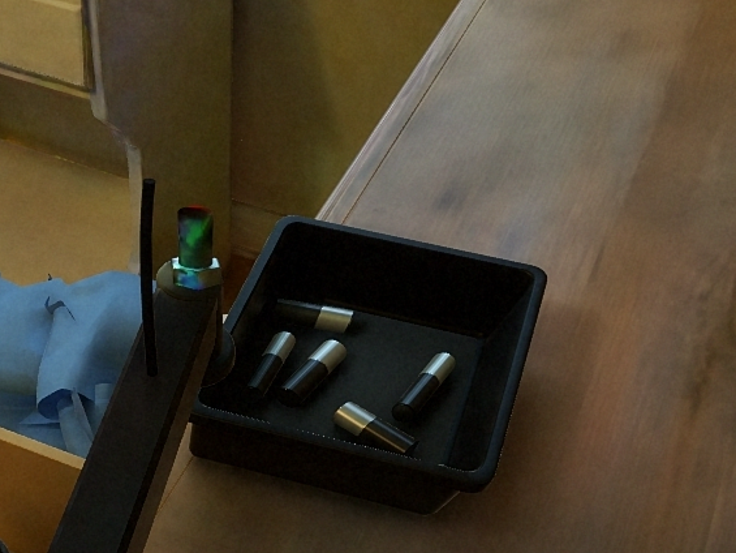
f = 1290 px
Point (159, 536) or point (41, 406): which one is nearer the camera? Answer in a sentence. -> For point (159, 536) versus point (41, 406), closer to the camera is point (159, 536).
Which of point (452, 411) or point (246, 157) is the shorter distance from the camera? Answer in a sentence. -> Between point (452, 411) and point (246, 157), the one more in the foreground is point (452, 411).
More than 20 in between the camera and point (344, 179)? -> yes
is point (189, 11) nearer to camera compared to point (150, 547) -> no
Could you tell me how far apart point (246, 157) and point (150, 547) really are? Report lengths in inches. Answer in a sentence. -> The segment joining point (246, 157) and point (150, 547) has a length of 50.3 in.
